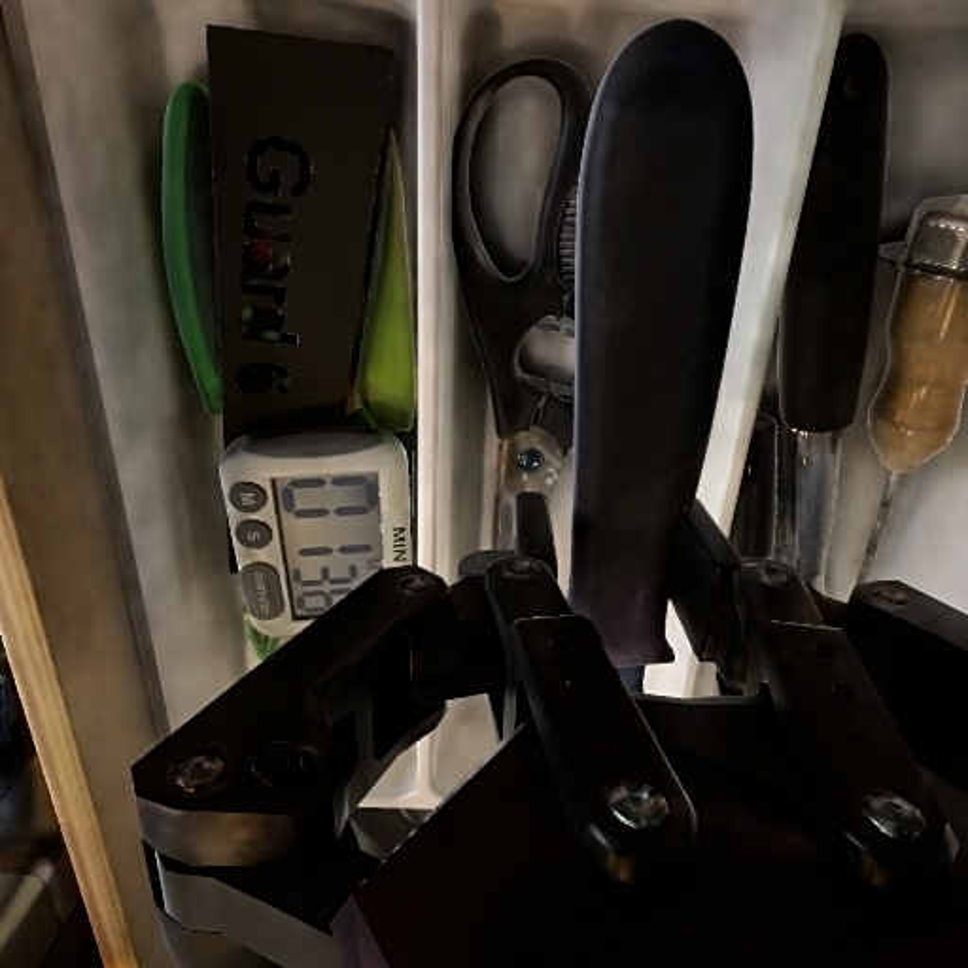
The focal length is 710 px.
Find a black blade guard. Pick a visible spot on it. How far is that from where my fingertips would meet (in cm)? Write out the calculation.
Where the fingertips would meet: pixel (600, 532), depth ~ 17.1 cm
Black blade guard: pixel (284, 159), depth ~ 19.5 cm
Ahead = object depth - fingertip depth = 19.5 - 17.1 = 2.4 cm
Right of the fingertips ~ -8.3 cm
Down from the fingertips ~ -10.1 cm
Total distance = sqrt(ahead**2 + right**2 + down**2) = sqrt(2.4**2 + (-8.3)**2 + (-10.1)**2) = 13.3 cm
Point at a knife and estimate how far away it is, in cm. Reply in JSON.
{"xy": [662, 165], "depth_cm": 12.5}
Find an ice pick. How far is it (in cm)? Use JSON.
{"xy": [938, 375], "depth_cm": 21.3}
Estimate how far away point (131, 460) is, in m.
0.221
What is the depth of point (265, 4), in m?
0.194
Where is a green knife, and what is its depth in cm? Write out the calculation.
Location: (375, 390)
Edge pixels: (363, 340), (414, 340)
Apparent size = 414 - 363 = 51 px
Actual size ~ 1.7 cm
Distance from the camera = focal length * actual size / apparent size = 710 * 1.7 / 51 = 23.7 cm
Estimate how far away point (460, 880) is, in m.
0.068
